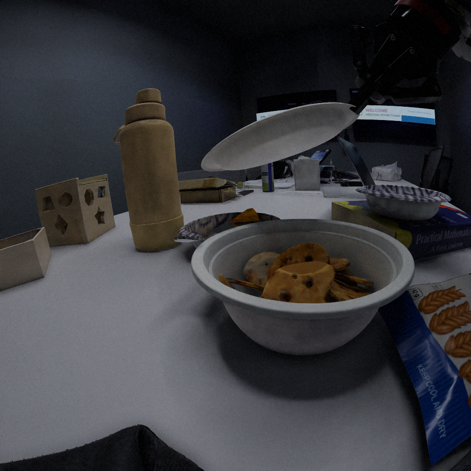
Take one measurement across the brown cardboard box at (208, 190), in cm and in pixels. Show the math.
True size ~ 8.8 cm
Opposite edges: (208, 177), (209, 203)
Size in pixels = sqrt((209 - 208)**2 + (203 - 177)**2) = 26 px
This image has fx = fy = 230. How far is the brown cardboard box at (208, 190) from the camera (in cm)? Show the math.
Depth = focal length * true size / size in pixels = 230 * 8.8 / 26 = 77.8 cm
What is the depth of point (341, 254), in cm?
19.7
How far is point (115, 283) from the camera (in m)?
0.248
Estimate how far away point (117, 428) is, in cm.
8.0
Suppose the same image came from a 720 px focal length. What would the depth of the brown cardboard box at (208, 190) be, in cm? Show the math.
Depth = focal length * true size / size in pixels = 720 * 8.8 / 26 = 243.7 cm
